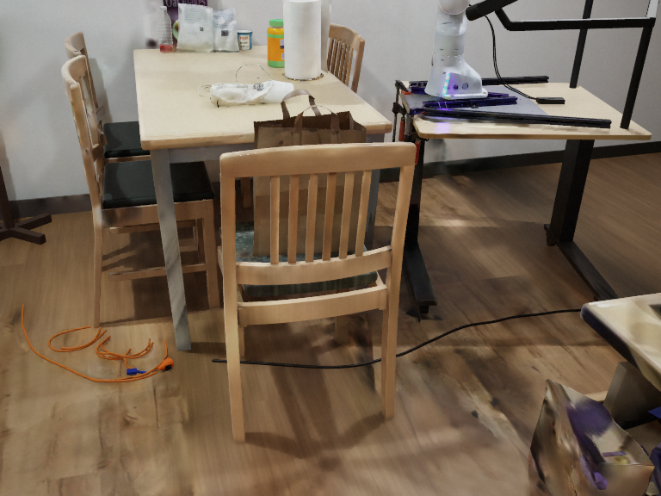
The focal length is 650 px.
1. Depth estimate for the chair @ (270, 161), please. Report lengths in metres. Format: JSON
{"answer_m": 1.45}
2. From where this photo was taken, how far away is the white food pouch @ (191, 21)? Report lengths in metres. Format: JSON
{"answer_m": 2.84}
3. farther from camera: the white paper towel roll @ (315, 15) than the point at (568, 444)? Format: JSON
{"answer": true}
4. How far off is the white cap @ (253, 94) from whoever took this picture? Report lengths in metres. Format: JSON
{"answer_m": 2.17}
5. What's the camera's distance to the point at (15, 57)? Report lengths in metres. Format: JSON
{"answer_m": 2.81}
6. How far from the camera would you say the point at (71, 394) is? Report lengths in metres. Format: JSON
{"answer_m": 2.02}
7. Estimate the camera's range to the point at (243, 448). Report lengths in metres. Format: JSON
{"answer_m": 1.83}
8. Please verify whether the lens is less than 2 m from the point at (536, 286). Format: JSON
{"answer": false}
